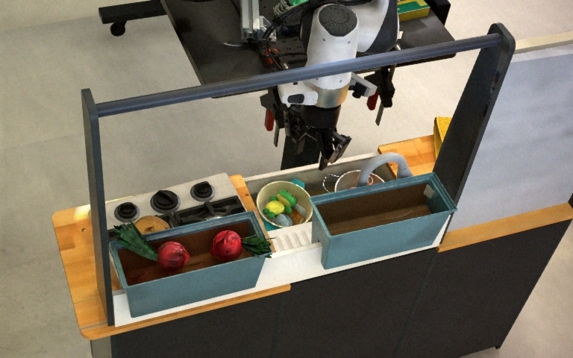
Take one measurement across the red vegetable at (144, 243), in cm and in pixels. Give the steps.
Actual size ≈ 13.7 cm
Edge pixels: (113, 228), (185, 264)
Size in the image = sqrt((185 - 113)^2 + (264 - 228)^2) = 80 px
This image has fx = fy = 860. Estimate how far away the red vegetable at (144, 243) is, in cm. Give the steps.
Distance = focal length * actual size / size in the image = 860 * 13.7 / 80 = 147.3 cm
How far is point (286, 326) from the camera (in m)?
1.782
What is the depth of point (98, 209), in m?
1.308
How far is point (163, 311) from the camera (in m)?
1.566
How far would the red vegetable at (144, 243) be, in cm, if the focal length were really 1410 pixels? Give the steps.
Distance = focal length * actual size / size in the image = 1410 * 13.7 / 80 = 241.5 cm
